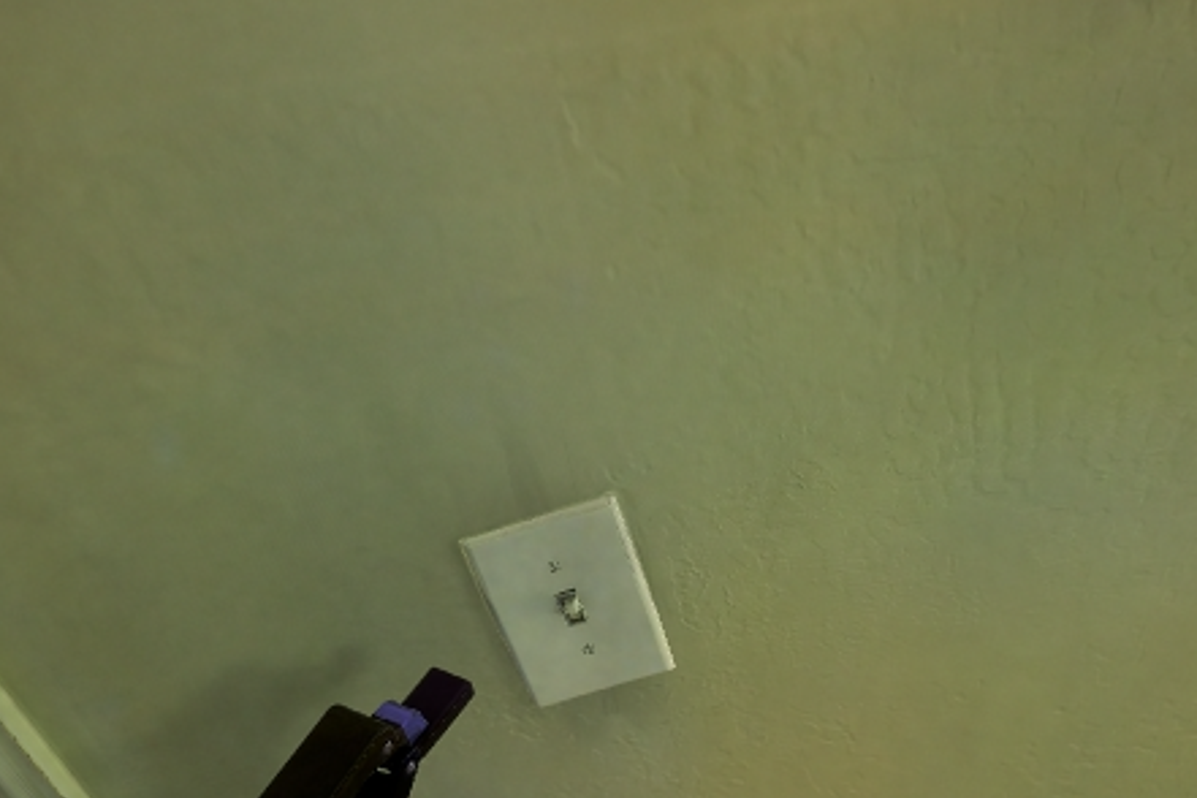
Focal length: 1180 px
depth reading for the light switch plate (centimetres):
59.1
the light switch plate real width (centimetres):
8.1
